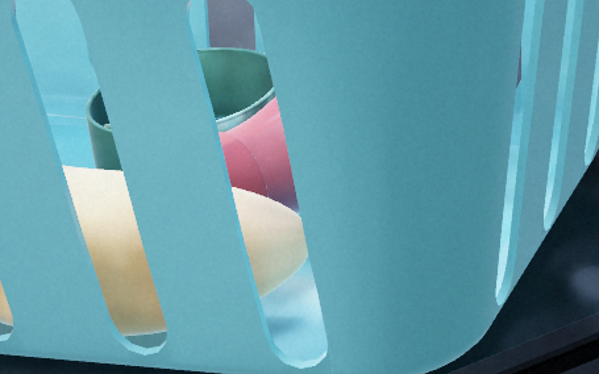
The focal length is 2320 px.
### Which is closer to the camera if you compare point (283, 157) and point (385, 41)?
A. point (385, 41)
B. point (283, 157)
A

### Depth of point (295, 204) from the viewer?
A. 46.7 cm
B. 215.9 cm
C. 100.4 cm
D. 464.4 cm
A

### Report the depth value at point (254, 293).
A. 27.0 cm
B. 61.4 cm
C. 40.7 cm
D. 17.9 cm
C

### Tell me if point (302, 256) is beyond 100 cm from the camera.
A. No
B. Yes
A

### What's the camera depth reading for point (553, 57)?
A. 28.6 cm
B. 42.2 cm
B

### Estimate how far from the lens point (560, 270) is.
A. 45.4 cm
B. 72.9 cm
A

